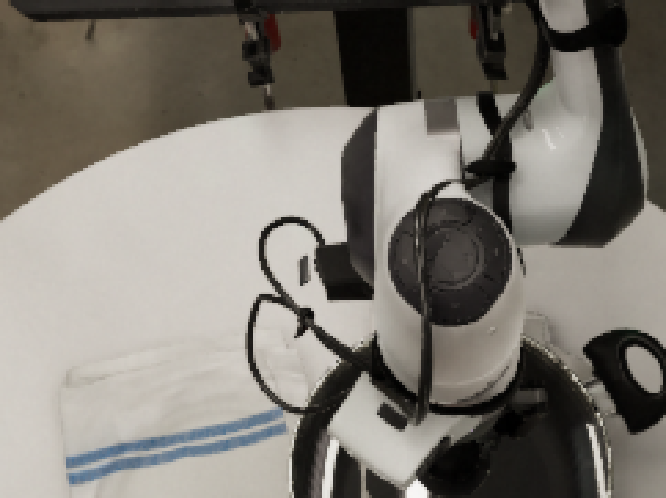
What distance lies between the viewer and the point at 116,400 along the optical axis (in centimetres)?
141.4

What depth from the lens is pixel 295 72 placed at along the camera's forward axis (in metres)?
2.33

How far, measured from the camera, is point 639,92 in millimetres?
2280

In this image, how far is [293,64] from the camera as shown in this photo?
233.1cm

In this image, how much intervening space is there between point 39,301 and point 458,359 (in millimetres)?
618

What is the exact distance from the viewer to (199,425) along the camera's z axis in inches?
55.39

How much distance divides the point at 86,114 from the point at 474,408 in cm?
140.7

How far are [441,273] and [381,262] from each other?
3.7cm

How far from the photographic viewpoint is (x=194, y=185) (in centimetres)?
149.8

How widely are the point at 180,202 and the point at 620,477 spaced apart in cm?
45.5

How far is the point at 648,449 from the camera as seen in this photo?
1376mm

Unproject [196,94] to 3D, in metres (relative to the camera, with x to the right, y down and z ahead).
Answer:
(-0.189, -0.214, 2.323)

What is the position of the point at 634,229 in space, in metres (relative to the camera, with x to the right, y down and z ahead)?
(0.262, -0.017, 1.452)

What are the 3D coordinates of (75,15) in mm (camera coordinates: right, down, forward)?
(-220, -200, 1433)

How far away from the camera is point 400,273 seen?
0.91m

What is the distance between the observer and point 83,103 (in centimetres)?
232.9
